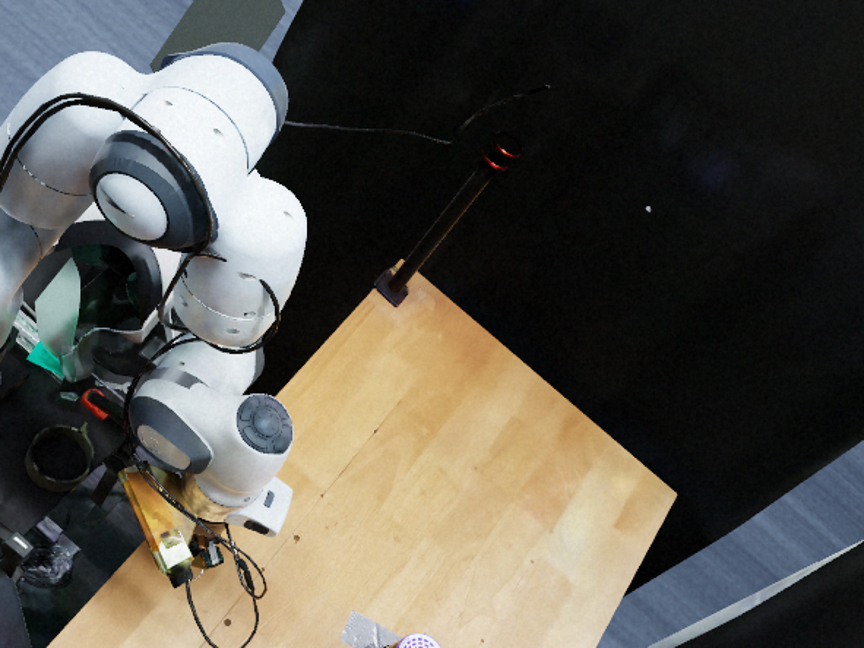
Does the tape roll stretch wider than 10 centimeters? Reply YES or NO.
NO
